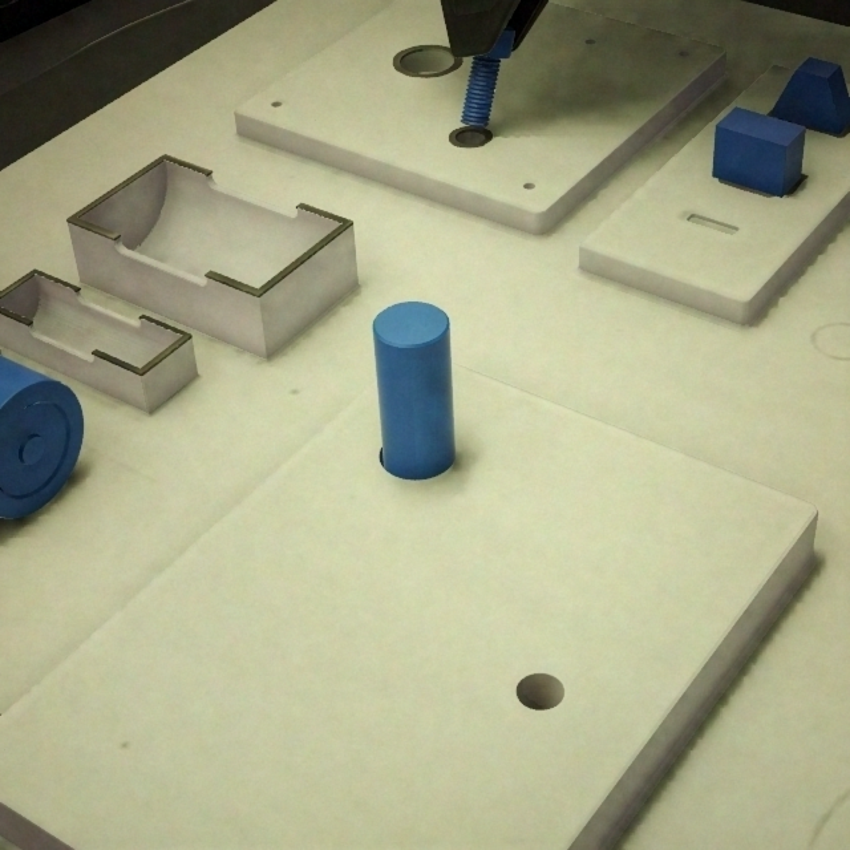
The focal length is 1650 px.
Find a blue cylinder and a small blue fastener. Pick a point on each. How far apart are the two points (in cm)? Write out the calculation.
Blue cylinder: at (397, 339), depth: about 33.9 cm
Small blue fastener: at (480, 108), depth: about 47.1 cm
Difference across the image: about 7.6 cm
Depth difference = 47.1 - 33.9 = 13.2 cm
Total distance = sqrt(difference across the image^2 + depth difference^2) = sqrt(7.6^2 + 13.2^2) = 15.2 cm
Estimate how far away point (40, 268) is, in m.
0.45
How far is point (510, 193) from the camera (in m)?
0.46
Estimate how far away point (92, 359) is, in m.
0.40
